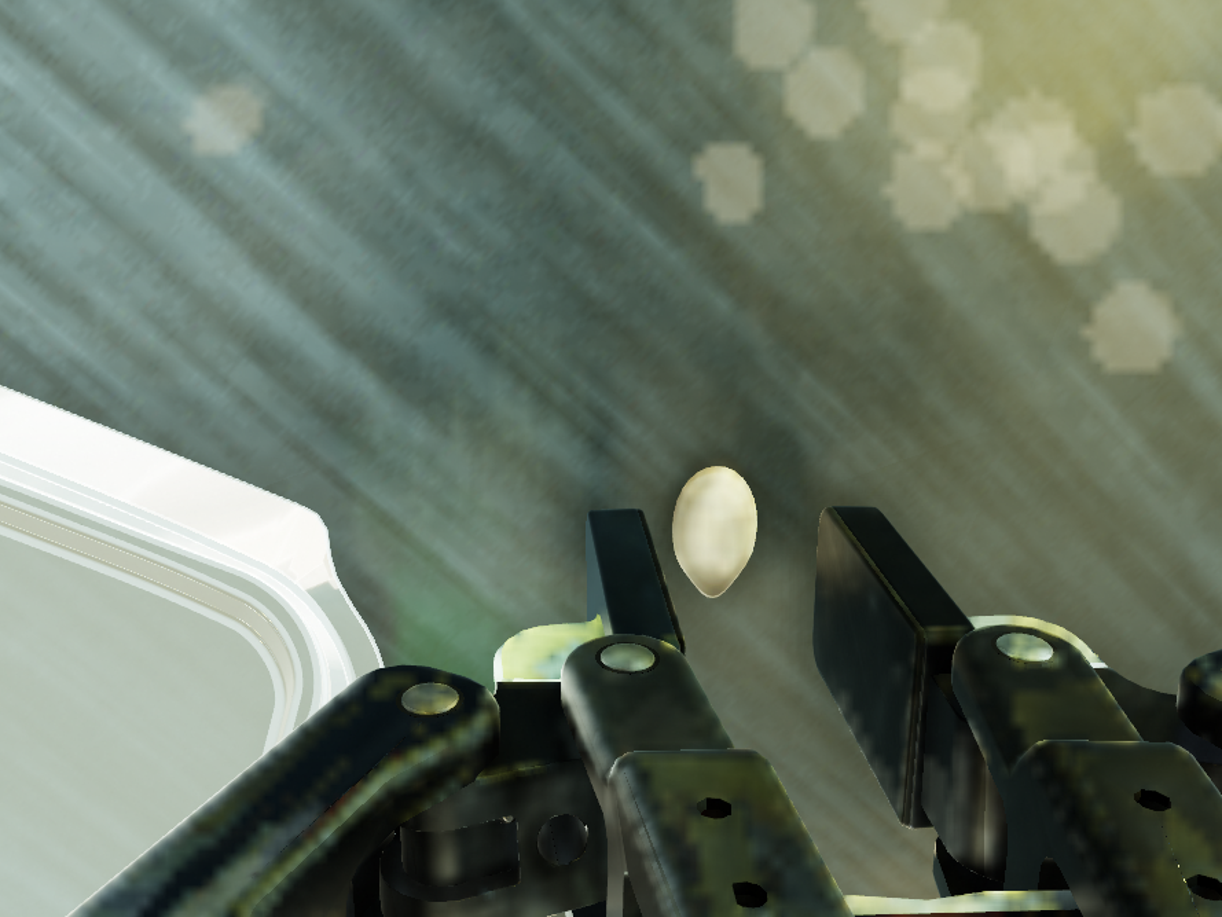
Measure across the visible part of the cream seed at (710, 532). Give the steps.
Actual size ≈ 1.1 cm
Opposite edges: (672, 532), (756, 532)
Apparent size = 756 - 672 = 84 px
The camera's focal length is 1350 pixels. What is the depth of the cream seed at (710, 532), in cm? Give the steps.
Distance = focal length × actual size / apparent size = 1350 × 1.1 / 84 = 17.7 cm
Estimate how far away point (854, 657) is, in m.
0.15
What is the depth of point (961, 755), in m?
0.13
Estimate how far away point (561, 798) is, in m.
0.12
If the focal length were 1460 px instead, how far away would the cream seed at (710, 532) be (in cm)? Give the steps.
Distance = focal length × actual size / apparent size = 1460 × 1.1 / 84 = 19.1 cm
